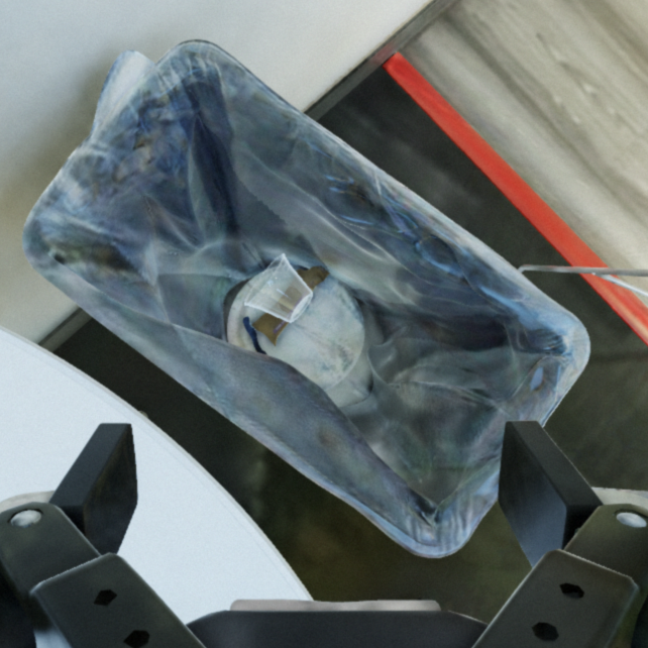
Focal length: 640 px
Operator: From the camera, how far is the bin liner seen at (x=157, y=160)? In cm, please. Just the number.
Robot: 63.8
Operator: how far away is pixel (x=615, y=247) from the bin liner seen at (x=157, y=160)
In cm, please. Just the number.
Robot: 117.2
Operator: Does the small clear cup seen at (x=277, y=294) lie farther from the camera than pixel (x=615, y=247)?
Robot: No
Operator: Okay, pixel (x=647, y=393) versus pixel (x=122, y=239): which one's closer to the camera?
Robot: pixel (x=122, y=239)
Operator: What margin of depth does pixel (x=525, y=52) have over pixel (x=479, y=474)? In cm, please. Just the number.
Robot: 89.0
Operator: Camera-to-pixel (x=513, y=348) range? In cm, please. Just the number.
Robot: 68.2
